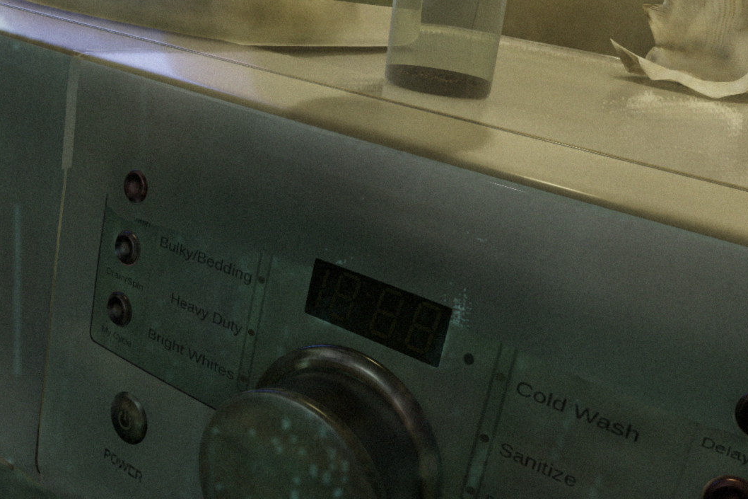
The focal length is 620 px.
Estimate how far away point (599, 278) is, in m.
0.130
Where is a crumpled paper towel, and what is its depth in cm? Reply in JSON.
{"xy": [744, 52], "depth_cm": 54.8}
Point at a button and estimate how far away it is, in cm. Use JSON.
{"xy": [125, 240], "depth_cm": 18.8}
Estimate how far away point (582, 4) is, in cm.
105.3
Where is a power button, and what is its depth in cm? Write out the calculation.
Position in the image: (132, 424)
Opposite edges: (129, 392), (129, 443)
Size in pixels = 443 - 392 = 51 px
Actual size ≈ 1.7 cm
Distance = focal length × actual size / size in pixels = 620 × 1.7 / 51 = 20.7 cm
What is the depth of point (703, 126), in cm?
28.6
